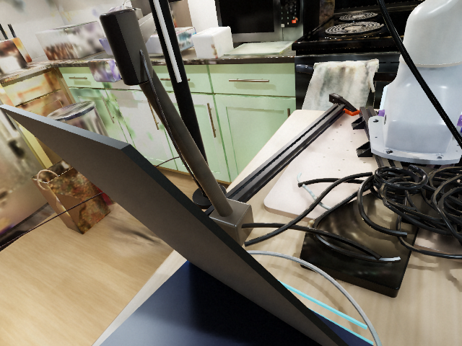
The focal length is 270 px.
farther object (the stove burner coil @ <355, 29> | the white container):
The white container.
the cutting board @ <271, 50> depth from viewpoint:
117 cm.
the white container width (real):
18 cm.
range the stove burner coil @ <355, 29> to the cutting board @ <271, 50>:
33 cm.
